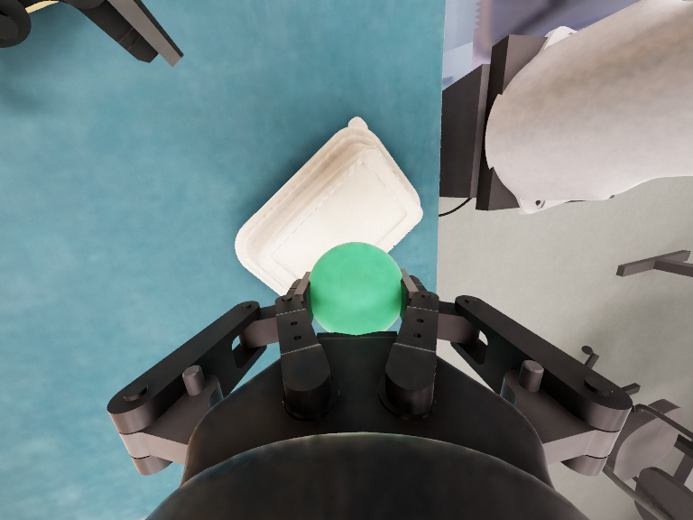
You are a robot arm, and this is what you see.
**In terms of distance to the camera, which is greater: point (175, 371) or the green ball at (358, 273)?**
green ball at (358, 273)

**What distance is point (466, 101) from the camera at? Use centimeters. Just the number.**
27.3

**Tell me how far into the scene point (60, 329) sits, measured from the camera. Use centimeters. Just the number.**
22.5

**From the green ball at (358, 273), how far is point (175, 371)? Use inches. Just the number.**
3.2

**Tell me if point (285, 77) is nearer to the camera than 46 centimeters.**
Yes.

